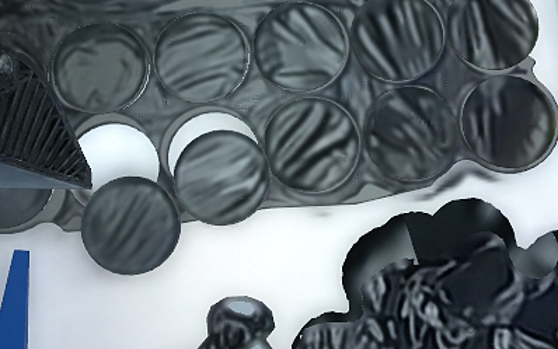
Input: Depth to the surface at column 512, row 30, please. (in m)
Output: approximately 0.296 m
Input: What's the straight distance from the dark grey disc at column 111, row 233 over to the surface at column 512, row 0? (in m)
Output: approximately 0.192 m
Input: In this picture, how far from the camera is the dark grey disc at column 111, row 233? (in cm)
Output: approximately 29.0 cm
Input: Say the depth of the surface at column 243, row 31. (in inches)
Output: approximately 11.9 in
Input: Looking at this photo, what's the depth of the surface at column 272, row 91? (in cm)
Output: approximately 29.7 cm
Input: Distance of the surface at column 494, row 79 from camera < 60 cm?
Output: yes
